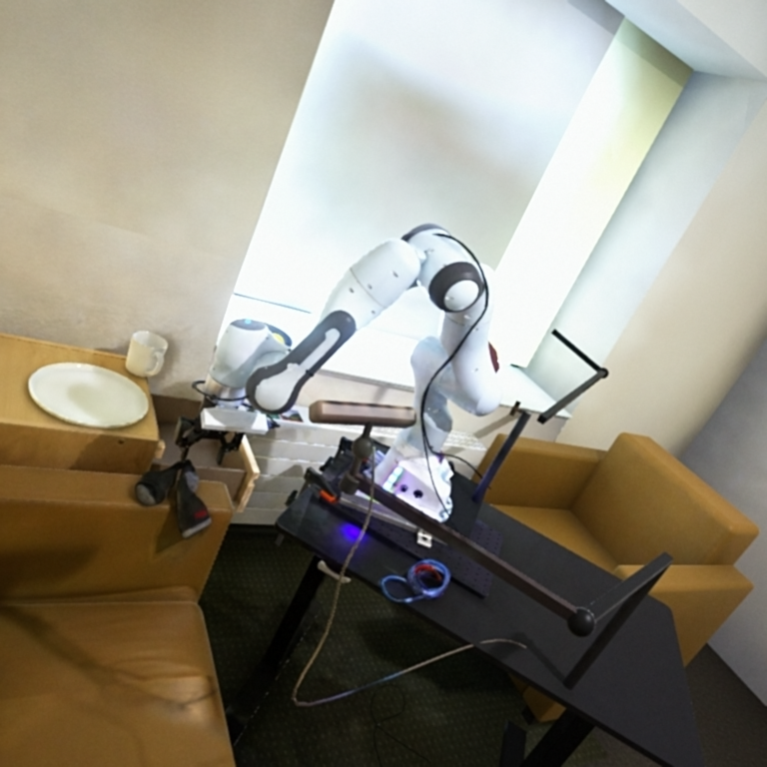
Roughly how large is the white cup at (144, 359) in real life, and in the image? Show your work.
Physical size ≈ 12.4 cm
Edge pixels: (141, 376), (151, 333)
Apparent size = √((151 − 141)² + (376 − 333)²) = 44 px
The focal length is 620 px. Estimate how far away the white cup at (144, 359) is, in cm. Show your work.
Distance from the camera = focal length × physical size / apparent size = 620 × 12.4 / 44 = 174.7 cm
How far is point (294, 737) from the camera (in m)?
1.769
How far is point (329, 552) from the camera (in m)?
1.354
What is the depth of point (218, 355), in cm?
123.9
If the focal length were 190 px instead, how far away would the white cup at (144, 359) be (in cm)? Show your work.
Distance from the camera = focal length × physical size / apparent size = 190 × 12.4 / 44 = 53.5 cm
